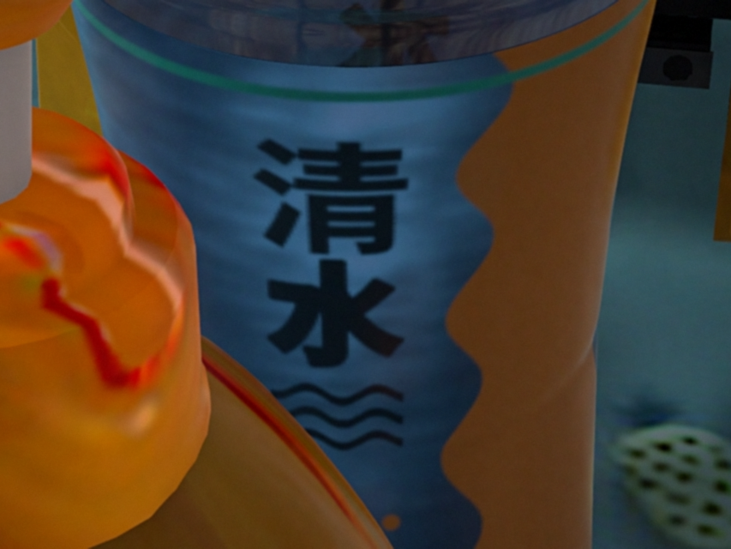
### What's the range from the camera to the point at (117,478)? Use cm. Round it. Write numbers in words.
twenty-two centimetres

### What's the range from the camera to the point at (571,181)? Use cm. Round it. Write numbers in words.
thirty-eight centimetres

### What's the range from the camera to the point at (59,45)? Use cm. Round it. Write numbers in words.
forty-five centimetres

